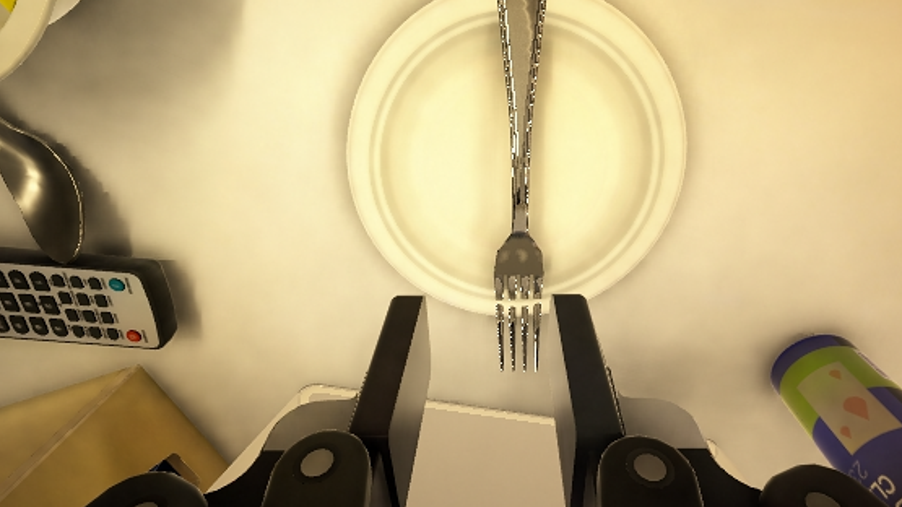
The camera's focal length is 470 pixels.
the silver spoon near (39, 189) along-axis offset from the jaw tips (centimetres): 13
pixel (507, 400) along-axis offset from the jaw tips (centimetres): 13
the silver fork near (529, 4) along-axis offset from the jaw tips (centimetres): 12
the remote control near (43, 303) along-axis offset from the jaw tips (centimetres): 11
pixel (683, 311) along-axis offset from the jaw tips (centimetres): 13
pixel (176, 260) along-axis offset from the jaw tips (centimetres): 14
